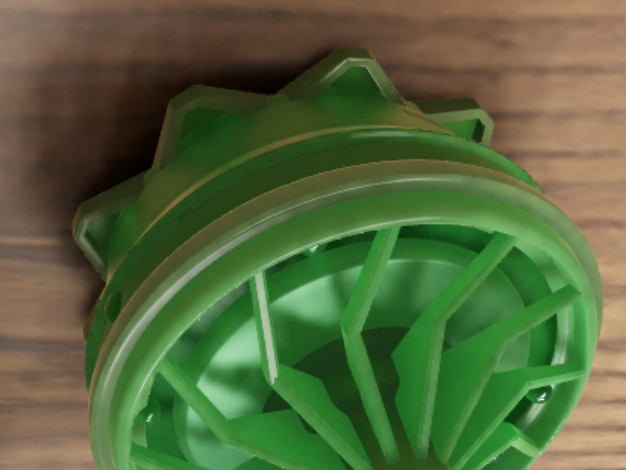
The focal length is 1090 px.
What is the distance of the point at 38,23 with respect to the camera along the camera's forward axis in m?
0.10

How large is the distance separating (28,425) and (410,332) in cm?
5.5

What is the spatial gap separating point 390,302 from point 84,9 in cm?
3.8

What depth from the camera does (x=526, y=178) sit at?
4.09 inches

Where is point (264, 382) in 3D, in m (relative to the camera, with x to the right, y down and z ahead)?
(-0.004, 0.013, 0.098)

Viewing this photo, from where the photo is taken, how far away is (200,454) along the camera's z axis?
103 millimetres

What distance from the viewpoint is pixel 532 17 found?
11.2 cm

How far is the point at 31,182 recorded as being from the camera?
107 millimetres

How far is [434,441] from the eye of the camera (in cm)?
9.6

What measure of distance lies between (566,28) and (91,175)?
2.02 inches

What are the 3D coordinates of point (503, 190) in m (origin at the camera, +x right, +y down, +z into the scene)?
(0.016, -0.004, 0.093)

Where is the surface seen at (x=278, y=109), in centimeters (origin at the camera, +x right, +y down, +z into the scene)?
(-0.3, -1.2, 10.4)

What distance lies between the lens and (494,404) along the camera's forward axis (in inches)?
3.95

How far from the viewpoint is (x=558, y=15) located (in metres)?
0.11

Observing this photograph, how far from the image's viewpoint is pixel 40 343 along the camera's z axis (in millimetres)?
121

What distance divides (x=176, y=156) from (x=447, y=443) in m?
0.04
